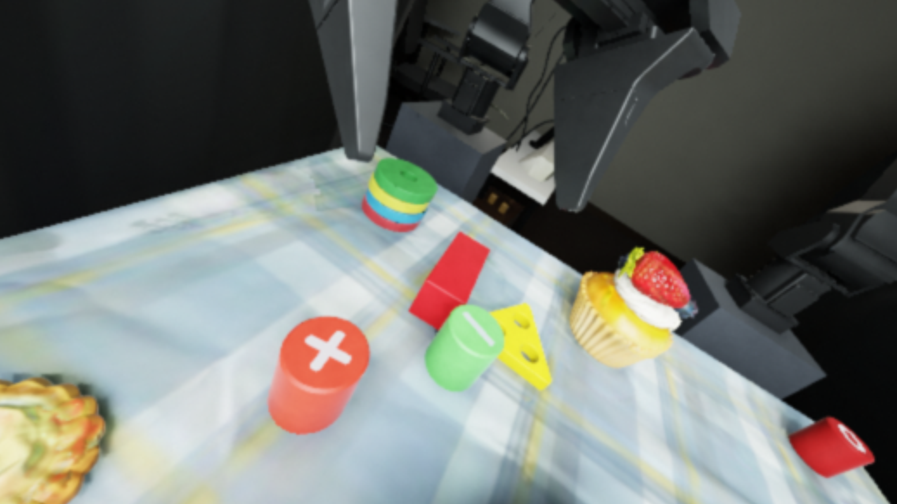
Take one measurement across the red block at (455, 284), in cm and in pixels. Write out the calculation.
Physical span ~ 2.4 cm
Edges: (431, 270), (470, 293)
Span in pixels = sqrt((470 - 431)**2 + (293 - 270)**2) = 45 px
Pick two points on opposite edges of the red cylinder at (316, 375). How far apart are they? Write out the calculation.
Physical span ~ 2.7 cm
Edges: (278, 356), (353, 393)
Span in pixels = sqrt((353 - 278)**2 + (393 - 356)**2) = 84 px
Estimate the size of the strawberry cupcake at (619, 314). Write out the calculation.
Physical span ~ 7.4 cm
Edges: (575, 337), (685, 282)
Span in pixels = sqrt((685 - 575)**2 + (337 - 282)**2) = 123 px
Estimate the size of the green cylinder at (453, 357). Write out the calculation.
Physical span ~ 3.9 cm
Edges: (433, 380), (491, 315)
Span in pixels = sqrt((491 - 433)**2 + (380 - 315)**2) = 87 px
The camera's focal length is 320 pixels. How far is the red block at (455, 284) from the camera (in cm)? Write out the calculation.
Distance from the camera = focal length * physical span / span in pixels = 320 * 2.4 / 45 = 17.1 cm
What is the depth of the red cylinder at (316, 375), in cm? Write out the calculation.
Distance from the camera = focal length * physical span / span in pixels = 320 * 2.7 / 84 = 10.3 cm
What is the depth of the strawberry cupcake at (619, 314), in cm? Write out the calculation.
Distance from the camera = focal length * physical span / span in pixels = 320 * 7.4 / 123 = 19.3 cm
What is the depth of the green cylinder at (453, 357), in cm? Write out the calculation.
Distance from the camera = focal length * physical span / span in pixels = 320 * 3.9 / 87 = 14.3 cm
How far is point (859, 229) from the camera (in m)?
0.35
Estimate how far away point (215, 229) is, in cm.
15.8
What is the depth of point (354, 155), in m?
0.08
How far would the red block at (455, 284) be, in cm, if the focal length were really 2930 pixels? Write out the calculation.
Distance from the camera = focal length * physical span / span in pixels = 2930 * 2.4 / 45 = 156.3 cm
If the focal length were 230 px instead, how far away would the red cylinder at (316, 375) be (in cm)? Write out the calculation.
Distance from the camera = focal length * physical span / span in pixels = 230 * 2.7 / 84 = 7.4 cm
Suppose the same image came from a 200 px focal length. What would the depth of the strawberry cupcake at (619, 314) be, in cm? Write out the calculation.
Distance from the camera = focal length * physical span / span in pixels = 200 * 7.4 / 123 = 12.0 cm
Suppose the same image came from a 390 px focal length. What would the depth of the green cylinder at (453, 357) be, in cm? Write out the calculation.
Distance from the camera = focal length * physical span / span in pixels = 390 * 3.9 / 87 = 17.5 cm
